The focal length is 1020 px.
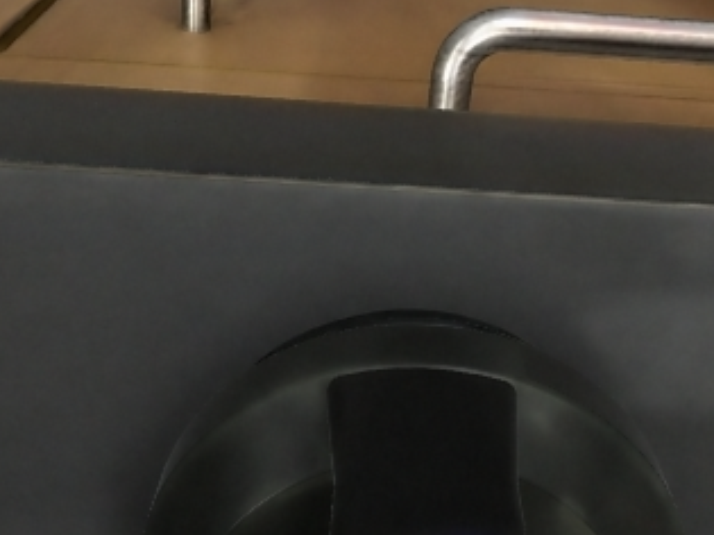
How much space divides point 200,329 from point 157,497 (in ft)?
0.098

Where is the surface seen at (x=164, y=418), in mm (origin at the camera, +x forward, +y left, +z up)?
(158, 30, -24)

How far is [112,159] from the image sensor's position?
14.5cm

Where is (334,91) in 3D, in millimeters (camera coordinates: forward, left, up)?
(282, 6, 47)

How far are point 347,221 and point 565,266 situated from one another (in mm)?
33

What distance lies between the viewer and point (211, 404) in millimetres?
133

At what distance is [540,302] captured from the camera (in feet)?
0.497

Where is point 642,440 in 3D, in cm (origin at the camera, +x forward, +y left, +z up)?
(13.2, -3.7, -2.3)

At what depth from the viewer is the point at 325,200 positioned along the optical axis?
0.143 m

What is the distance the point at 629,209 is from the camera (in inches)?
5.72

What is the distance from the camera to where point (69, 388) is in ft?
0.510

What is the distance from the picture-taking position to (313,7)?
1.279 feet

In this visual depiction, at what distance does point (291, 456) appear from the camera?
12.1 cm

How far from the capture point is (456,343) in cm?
12.6

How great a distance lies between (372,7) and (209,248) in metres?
0.271
